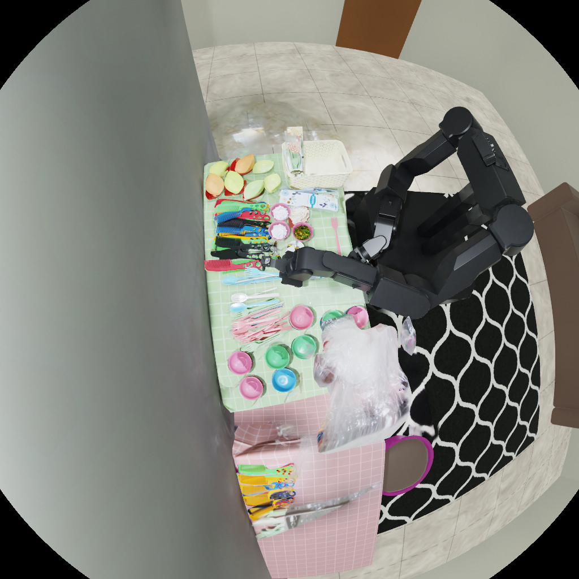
From the camera, how far is pixel (277, 486)? Use a full sentence.
The distance between the lens and pixel (277, 486) is 27.2 inches.
Which is at a greater distance from the camera, pixel (321, 361) or pixel (275, 307)? Use a full sentence.
In terms of distance to the camera, between pixel (321, 361) and pixel (275, 307) the larger belongs to pixel (275, 307).
Which sits in front relative to the camera, pixel (372, 216) or pixel (362, 500)? Use a full sentence.
Comparing pixel (372, 216) and pixel (362, 500), the smaller distance from the camera belongs to pixel (362, 500).
Depth of pixel (361, 339) from the viewer? Use a full sentence.
Pixel (361, 339) has a depth from the camera of 24.6 inches.
How far is pixel (478, 180) from me, looking through this camera? Use a full sentence.
In this image, the depth of pixel (478, 180) is roughly 20.0 inches.
